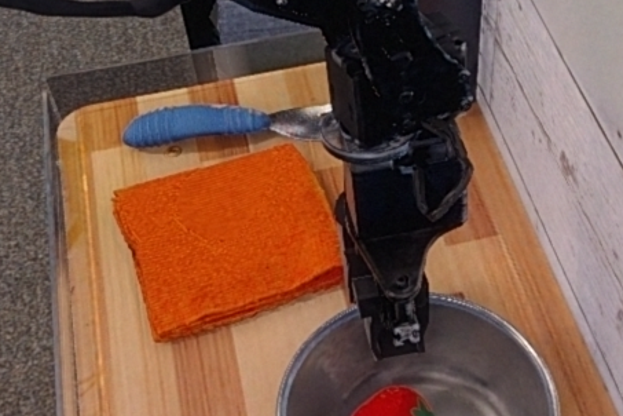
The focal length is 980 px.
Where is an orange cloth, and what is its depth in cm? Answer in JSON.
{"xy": [279, 245], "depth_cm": 50.8}
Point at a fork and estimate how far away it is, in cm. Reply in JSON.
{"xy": [219, 119], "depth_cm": 55.6}
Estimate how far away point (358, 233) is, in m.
0.393
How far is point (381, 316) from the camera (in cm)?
39.8
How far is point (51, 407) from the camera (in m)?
1.068
